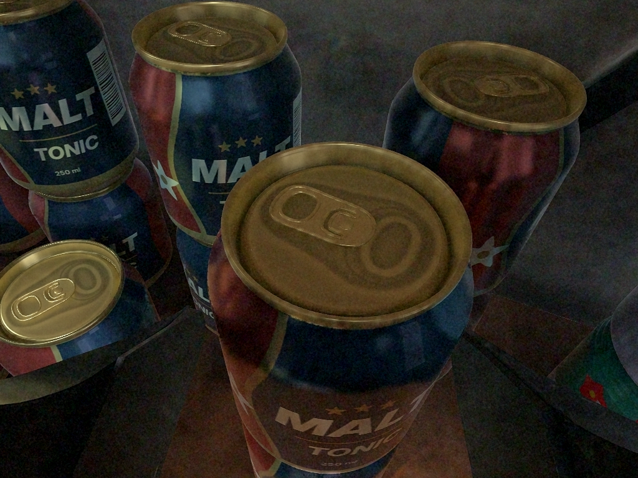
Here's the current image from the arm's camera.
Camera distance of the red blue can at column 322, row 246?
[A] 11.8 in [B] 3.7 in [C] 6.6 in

B

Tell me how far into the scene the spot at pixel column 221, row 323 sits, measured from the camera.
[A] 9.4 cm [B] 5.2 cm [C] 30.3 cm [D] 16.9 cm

A

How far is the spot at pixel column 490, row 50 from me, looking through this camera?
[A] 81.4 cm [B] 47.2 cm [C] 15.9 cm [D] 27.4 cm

C

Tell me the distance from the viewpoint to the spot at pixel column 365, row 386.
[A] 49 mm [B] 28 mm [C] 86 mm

C

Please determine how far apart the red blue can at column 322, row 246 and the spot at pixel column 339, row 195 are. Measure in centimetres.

1.7 cm

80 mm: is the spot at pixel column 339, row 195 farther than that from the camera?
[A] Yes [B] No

A

